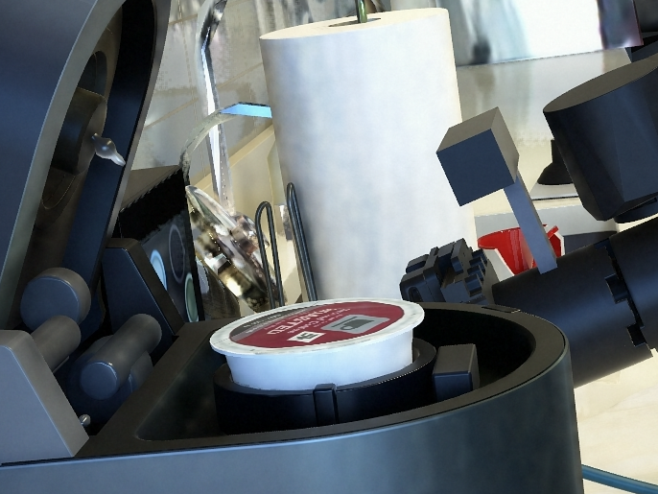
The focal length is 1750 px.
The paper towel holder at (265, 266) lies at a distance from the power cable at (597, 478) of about 0.41 m.
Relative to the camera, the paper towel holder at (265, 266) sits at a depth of 1.37 m.
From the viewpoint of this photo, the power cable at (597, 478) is 1.03 m away.
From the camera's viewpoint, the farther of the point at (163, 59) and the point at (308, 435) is the point at (163, 59).
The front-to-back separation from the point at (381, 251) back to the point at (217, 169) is 0.74 m.
